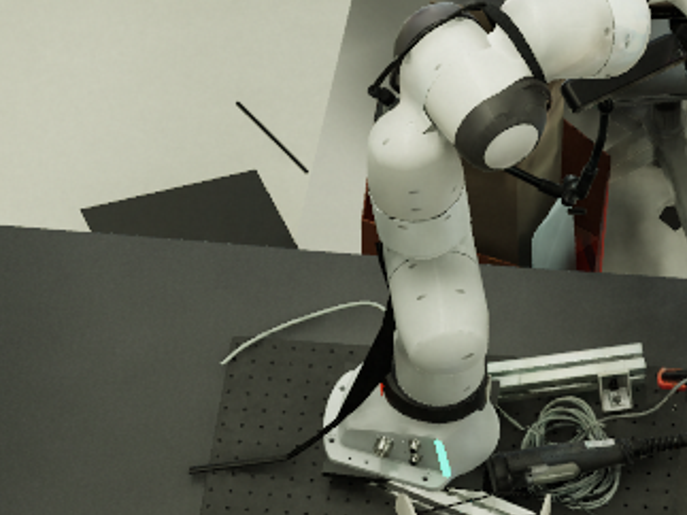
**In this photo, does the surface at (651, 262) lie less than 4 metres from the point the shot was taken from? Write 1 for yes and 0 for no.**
0

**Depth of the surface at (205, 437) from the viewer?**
around 4.53 metres

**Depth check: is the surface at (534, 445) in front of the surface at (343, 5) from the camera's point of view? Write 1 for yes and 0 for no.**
1

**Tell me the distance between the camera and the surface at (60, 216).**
around 5.65 metres

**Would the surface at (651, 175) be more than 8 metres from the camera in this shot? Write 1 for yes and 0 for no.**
0

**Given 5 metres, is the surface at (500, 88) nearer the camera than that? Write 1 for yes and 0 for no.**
1

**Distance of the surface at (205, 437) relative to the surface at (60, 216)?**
around 1.19 metres

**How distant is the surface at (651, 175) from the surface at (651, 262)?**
around 0.17 metres

